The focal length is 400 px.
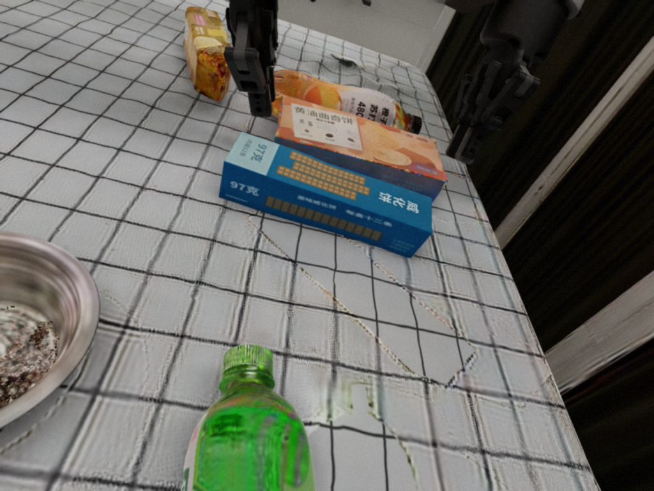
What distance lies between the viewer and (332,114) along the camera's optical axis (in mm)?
478

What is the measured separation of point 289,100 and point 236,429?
38.0 cm

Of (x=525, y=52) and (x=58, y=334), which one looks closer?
(x=58, y=334)

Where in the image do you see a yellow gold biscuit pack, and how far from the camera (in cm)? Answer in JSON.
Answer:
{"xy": [211, 38], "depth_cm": 52.0}

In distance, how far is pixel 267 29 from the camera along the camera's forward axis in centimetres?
34.9

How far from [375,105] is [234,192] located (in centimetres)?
24.0

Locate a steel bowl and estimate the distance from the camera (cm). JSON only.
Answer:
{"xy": [29, 265], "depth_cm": 25.3}

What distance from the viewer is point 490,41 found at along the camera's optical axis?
43.7cm

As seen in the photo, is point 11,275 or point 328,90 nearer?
point 11,275

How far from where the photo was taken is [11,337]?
249 mm

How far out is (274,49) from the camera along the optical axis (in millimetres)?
408

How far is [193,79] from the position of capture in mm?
526

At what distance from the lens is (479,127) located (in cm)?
44.0

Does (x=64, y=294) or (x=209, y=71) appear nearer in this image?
(x=64, y=294)

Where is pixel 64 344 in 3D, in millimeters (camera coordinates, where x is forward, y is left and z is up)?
(230, 150, -57)

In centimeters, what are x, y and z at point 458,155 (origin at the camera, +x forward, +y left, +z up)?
(45.9, -15.0, 10.3)

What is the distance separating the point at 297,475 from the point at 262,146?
28.7 centimetres

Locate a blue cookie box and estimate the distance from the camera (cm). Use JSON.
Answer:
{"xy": [279, 169], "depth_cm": 37.3}

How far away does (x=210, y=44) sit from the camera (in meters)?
0.51

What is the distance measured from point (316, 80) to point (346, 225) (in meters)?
0.22
